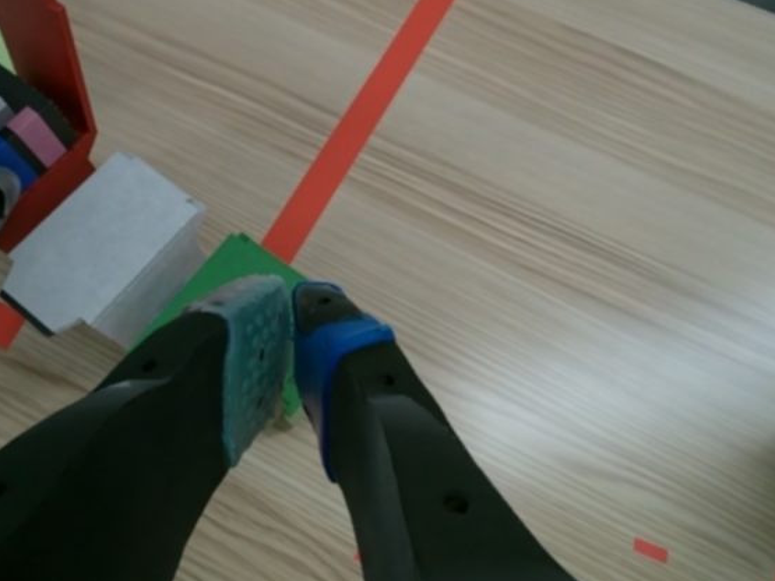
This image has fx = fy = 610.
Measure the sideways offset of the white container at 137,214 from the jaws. Left by 0.076 m.
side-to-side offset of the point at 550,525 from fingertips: Right by 0.102 m.
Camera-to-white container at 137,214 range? ~0.246 m.
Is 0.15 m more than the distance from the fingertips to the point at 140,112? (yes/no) No.
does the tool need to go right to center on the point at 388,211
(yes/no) Yes.
